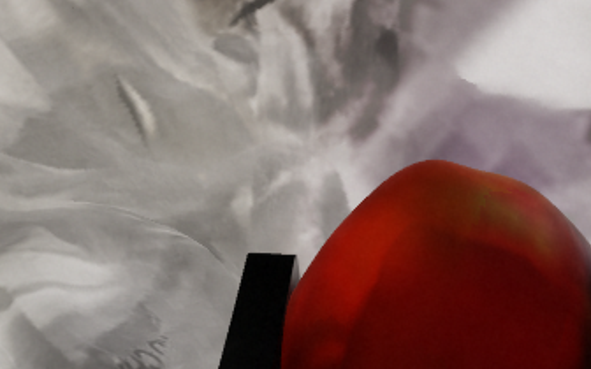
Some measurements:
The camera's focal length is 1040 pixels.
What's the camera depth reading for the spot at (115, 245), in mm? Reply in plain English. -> Roughly 198 mm.
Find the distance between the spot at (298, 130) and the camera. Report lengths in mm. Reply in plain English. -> Roughly 173 mm.
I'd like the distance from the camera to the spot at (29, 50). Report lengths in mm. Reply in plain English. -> 167 mm from the camera.
